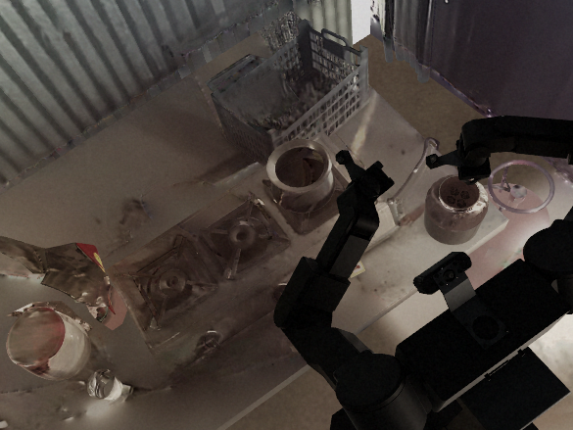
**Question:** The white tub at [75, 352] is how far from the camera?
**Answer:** It's about 1.46 m away.

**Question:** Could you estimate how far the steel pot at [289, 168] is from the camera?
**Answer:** It's about 1.55 m away.

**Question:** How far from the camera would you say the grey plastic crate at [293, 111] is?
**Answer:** 1.88 m or so.

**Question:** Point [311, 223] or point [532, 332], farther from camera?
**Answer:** Point [311, 223], it's more distant.

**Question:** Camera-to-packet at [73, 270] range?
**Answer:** That's 1.41 m.

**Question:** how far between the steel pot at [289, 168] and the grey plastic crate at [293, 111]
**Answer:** I'd say 0.40 m.

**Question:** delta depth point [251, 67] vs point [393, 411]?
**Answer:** Close to 0.96 m.

